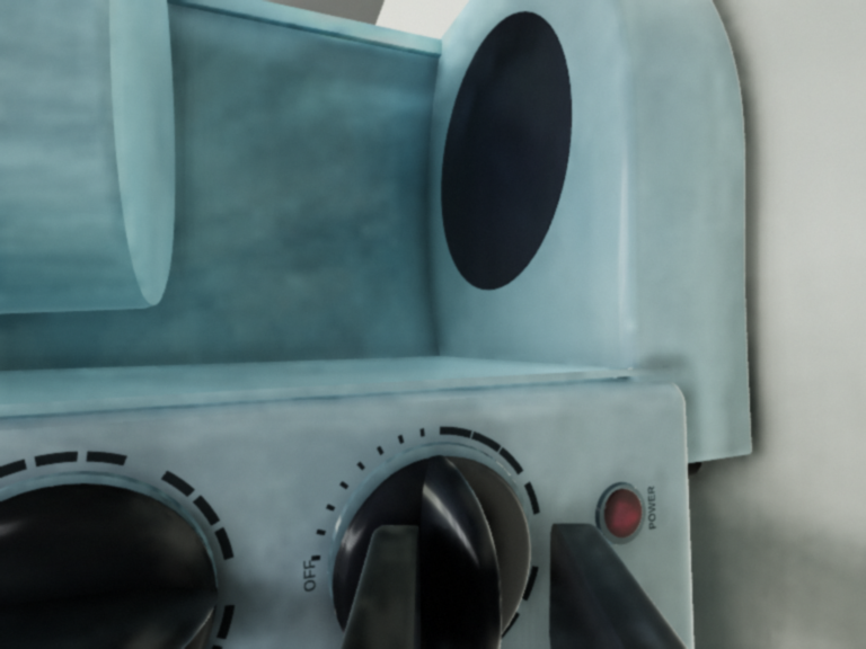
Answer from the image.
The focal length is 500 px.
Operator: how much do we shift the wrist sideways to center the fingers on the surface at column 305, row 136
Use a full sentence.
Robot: To be in line with the surface at column 305, row 136, the fingertips should slide 5.8 centimetres left.
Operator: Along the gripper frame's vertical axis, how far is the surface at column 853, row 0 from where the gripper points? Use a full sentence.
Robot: The up/down move of the end effector in its own frame that lines it up with the surface at column 853, row 0 is 10.8 centimetres up.
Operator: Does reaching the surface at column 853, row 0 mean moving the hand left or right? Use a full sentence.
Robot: Relative to the end effector, the surface at column 853, row 0 falls on the right.
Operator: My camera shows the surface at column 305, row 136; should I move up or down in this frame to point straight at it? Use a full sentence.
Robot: In the wrist camera frame, the gripper points at the surface at column 305, row 136 by going up.
